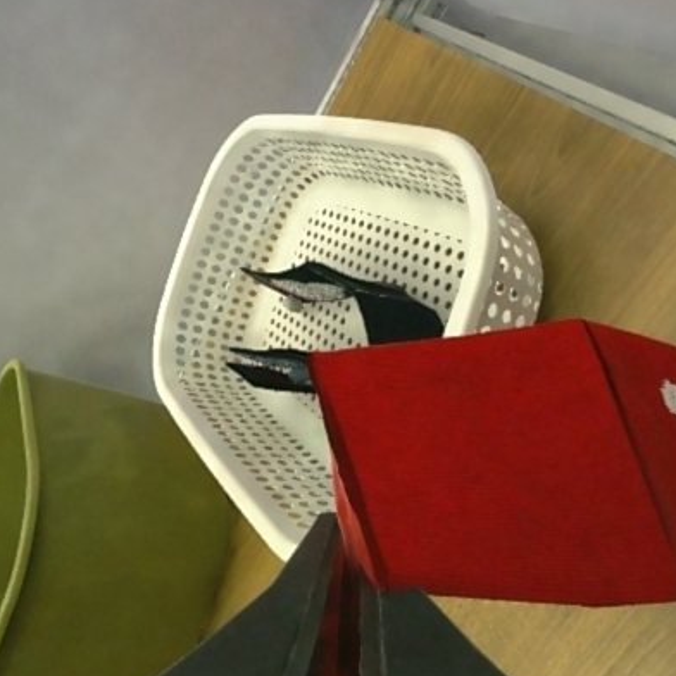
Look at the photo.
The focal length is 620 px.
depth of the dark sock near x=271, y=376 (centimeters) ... 47.4
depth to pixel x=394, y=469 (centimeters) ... 10.9
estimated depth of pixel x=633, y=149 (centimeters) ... 31.8
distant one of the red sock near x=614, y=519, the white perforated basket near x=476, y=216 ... white perforated basket
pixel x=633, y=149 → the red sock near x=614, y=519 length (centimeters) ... 26.2
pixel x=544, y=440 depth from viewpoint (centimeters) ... 12.6
